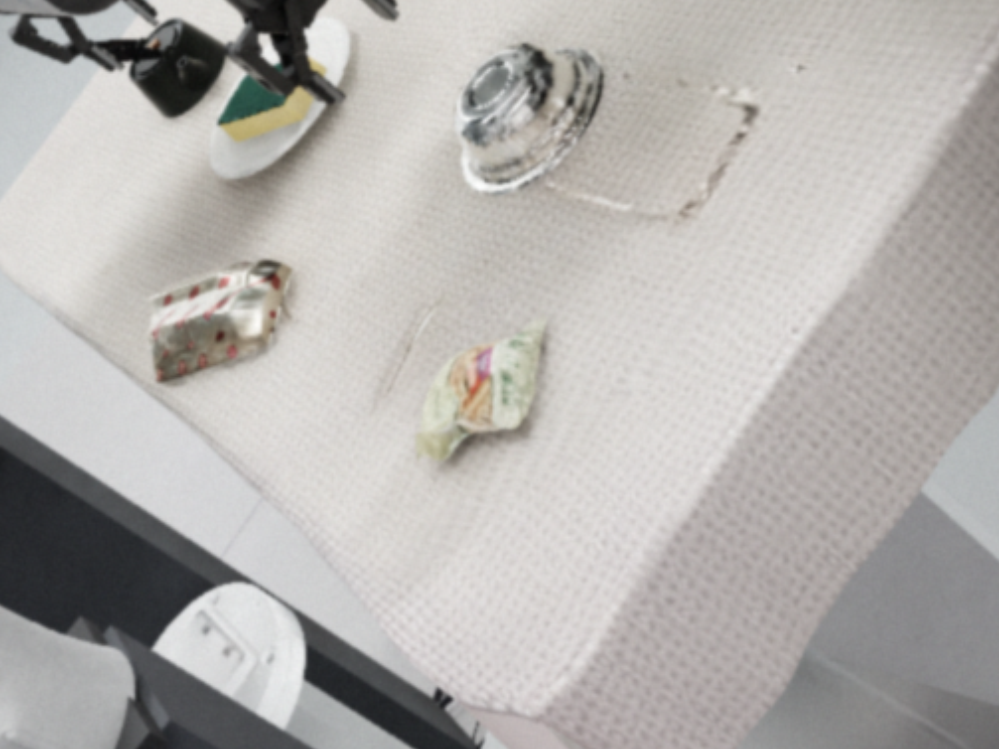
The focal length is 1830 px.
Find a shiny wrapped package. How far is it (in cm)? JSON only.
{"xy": [199, 320], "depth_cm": 146.7}
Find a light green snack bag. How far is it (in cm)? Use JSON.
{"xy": [449, 408], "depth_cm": 117.4}
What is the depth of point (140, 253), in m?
1.71
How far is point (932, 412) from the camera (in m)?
1.06
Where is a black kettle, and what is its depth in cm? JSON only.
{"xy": [193, 46], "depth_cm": 180.4}
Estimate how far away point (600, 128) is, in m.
1.28
